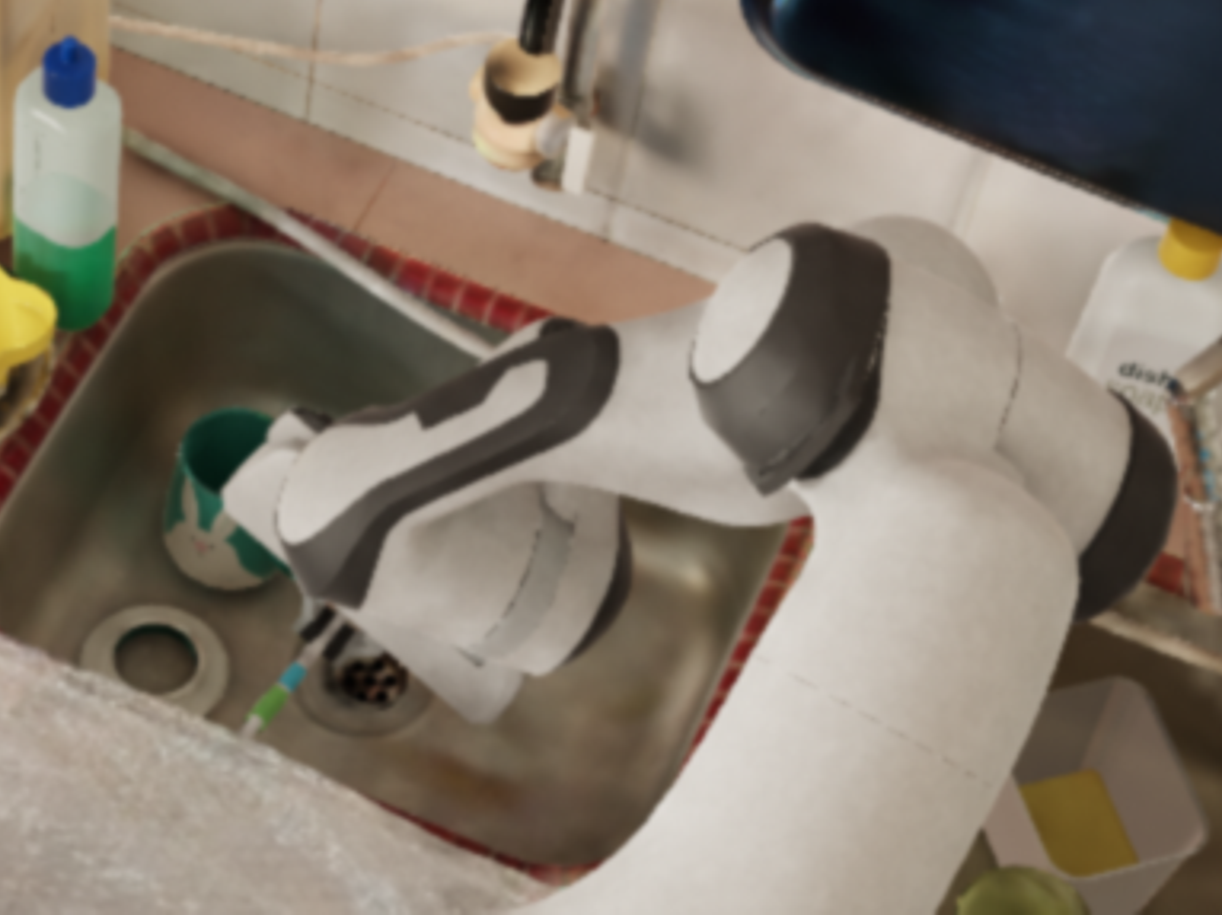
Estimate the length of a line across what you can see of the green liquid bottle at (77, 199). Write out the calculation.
Actual size ≈ 5.8 cm
Endpoints: (13, 199), (117, 199)
Size in the image = 117 − 13 = 104 px
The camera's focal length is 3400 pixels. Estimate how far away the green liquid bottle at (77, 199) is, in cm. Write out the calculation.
Depth = focal length × actual size / size in the image = 3400 × 5.8 / 104 = 189.6 cm
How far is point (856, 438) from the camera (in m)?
1.342
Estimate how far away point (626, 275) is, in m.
2.057
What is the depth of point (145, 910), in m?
1.732
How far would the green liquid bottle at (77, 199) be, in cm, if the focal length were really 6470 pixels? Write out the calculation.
Depth = focal length × actual size / size in the image = 6470 × 5.8 / 104 = 360.8 cm
